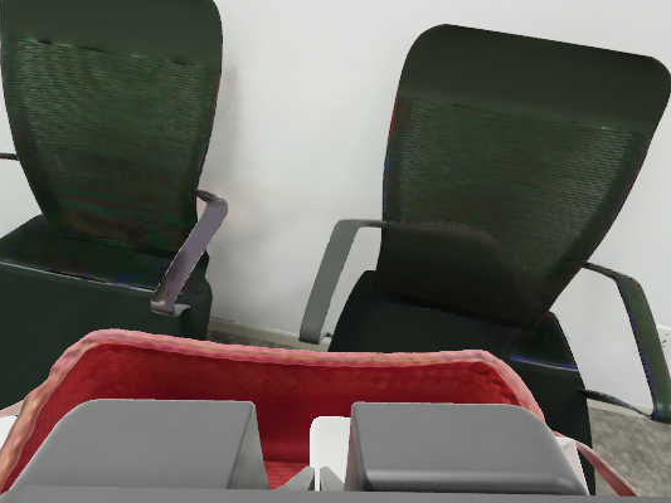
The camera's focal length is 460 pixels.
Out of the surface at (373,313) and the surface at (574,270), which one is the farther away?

The surface at (373,313) sits farther back.

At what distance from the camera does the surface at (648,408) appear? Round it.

Estimated at 1.41 m.

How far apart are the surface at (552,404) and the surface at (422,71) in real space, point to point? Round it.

I'd say 0.68 m.

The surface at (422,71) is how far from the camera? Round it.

Estimated at 0.81 m.

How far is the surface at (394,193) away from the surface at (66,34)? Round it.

Close to 0.69 m.

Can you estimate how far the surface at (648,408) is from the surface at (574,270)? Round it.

Roughly 0.83 m.

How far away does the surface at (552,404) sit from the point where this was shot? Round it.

Roughly 0.92 m.

